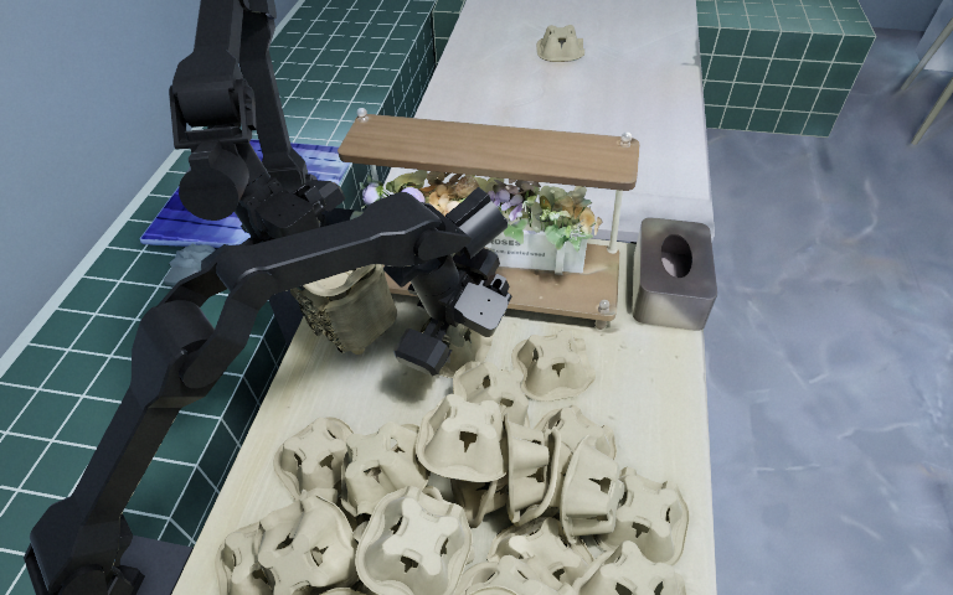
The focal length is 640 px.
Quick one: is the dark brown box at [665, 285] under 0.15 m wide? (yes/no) Yes.
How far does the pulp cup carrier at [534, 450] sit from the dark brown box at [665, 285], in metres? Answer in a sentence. Measured point to point, the dark brown box at [665, 285] and the pulp cup carrier at [534, 450] are 0.35 m apart.
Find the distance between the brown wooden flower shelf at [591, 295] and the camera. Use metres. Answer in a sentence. The camera is separated from the brown wooden flower shelf at [591, 295] by 0.94 m.
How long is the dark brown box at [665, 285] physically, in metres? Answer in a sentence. Tip to tip, the dark brown box at [665, 285] measures about 0.17 m.
